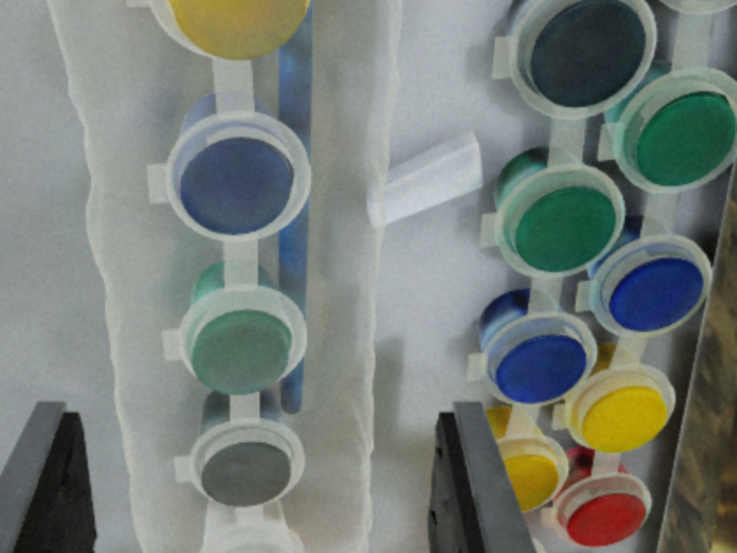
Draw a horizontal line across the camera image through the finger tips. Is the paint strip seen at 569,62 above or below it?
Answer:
above
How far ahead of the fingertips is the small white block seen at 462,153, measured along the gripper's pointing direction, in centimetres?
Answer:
3.1 centimetres
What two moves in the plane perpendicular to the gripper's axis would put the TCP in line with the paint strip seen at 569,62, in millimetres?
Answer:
right 42 millimetres, then up 55 millimetres
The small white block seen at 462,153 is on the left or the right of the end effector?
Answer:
right
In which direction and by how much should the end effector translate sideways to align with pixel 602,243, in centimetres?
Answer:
right 5.3 centimetres
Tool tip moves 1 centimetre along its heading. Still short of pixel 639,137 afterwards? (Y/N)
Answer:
Y
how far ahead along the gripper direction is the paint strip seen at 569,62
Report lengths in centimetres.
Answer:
2.0 centimetres
